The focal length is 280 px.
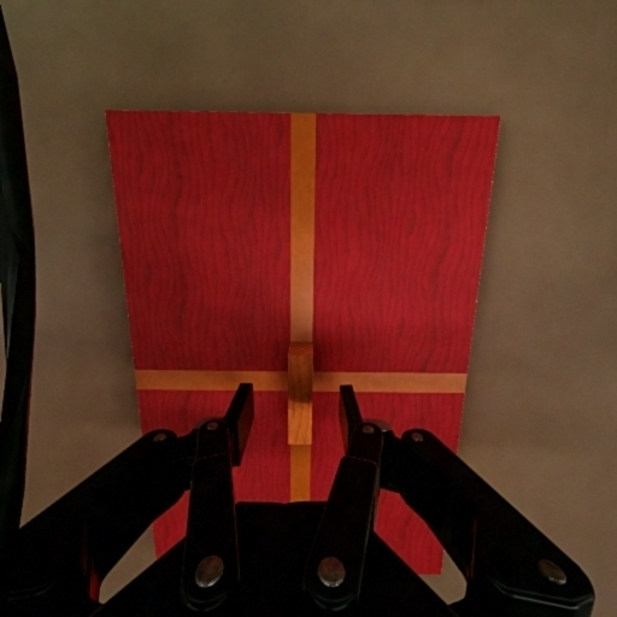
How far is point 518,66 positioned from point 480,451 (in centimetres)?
26.4

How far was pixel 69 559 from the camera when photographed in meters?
0.066

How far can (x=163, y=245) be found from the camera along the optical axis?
0.565 feet

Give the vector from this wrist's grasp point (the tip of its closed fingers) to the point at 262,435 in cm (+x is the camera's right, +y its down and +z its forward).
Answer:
(-2.5, 3.7, 3.5)

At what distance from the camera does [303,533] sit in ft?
0.249

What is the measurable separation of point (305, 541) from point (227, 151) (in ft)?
0.591

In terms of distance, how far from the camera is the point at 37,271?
195 mm

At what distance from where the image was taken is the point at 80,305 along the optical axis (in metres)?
0.200

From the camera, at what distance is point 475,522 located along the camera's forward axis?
78mm

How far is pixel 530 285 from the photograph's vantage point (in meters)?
0.198

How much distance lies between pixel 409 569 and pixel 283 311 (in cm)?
13.3

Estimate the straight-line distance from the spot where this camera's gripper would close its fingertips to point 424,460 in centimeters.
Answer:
8.0

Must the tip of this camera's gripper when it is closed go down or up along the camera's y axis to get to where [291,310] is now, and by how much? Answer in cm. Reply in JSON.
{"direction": "up", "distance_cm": 5.0}

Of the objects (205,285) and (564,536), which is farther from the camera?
(564,536)

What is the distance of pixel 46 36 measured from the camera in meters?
0.168

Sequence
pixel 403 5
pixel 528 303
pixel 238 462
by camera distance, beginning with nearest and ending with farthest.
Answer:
pixel 238 462 → pixel 403 5 → pixel 528 303

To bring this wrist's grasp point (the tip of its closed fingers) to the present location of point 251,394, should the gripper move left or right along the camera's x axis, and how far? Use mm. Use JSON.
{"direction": "left", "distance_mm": 24}

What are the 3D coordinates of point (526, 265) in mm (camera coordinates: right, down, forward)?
(150, -29, 195)

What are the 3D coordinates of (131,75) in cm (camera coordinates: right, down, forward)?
(-10.7, -14.2, 17.3)

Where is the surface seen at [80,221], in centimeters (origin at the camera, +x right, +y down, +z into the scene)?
(-15.2, -5.8, 18.9)

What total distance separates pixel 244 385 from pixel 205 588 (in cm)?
9.9

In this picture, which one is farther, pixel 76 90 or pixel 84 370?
pixel 84 370

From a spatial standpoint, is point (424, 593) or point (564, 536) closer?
point (424, 593)

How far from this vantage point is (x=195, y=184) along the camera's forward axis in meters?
0.165

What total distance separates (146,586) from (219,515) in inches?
0.75

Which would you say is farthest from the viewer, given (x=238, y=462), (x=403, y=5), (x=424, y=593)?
(x=403, y=5)

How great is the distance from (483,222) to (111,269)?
243mm
